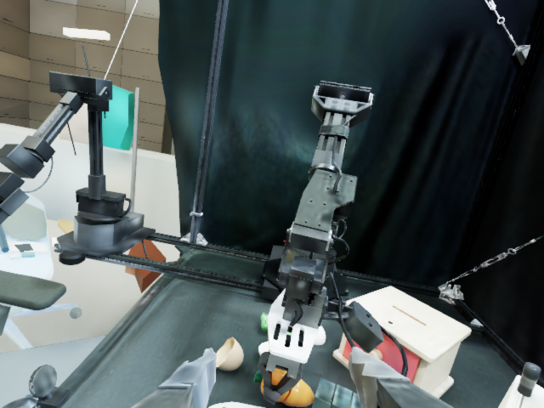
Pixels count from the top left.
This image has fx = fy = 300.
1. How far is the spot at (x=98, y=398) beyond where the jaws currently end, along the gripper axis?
Approx. 17.8 cm
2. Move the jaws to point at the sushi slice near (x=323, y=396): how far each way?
6.4 cm right and 26.2 cm down
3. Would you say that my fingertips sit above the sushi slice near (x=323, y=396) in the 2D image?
Yes
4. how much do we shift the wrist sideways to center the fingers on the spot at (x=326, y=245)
6.0 cm right
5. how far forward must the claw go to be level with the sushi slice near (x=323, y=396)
Approx. 19.2 cm
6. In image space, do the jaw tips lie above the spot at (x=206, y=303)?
No
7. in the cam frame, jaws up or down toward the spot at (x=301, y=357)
Down
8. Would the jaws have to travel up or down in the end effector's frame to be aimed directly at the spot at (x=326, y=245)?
Down
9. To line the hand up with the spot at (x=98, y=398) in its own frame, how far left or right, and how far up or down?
22.5 cm left and 24.7 cm down
